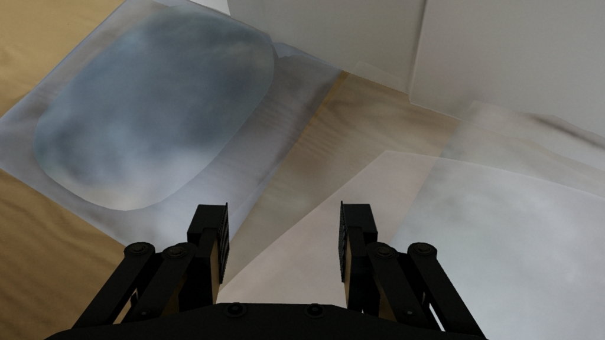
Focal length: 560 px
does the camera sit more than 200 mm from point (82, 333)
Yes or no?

No.

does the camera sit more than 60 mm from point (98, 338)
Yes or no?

Yes.

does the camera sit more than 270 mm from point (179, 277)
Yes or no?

No.

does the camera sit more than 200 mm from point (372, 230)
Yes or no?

No.

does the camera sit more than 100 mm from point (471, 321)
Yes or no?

Yes.

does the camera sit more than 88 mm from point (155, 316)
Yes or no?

Yes.

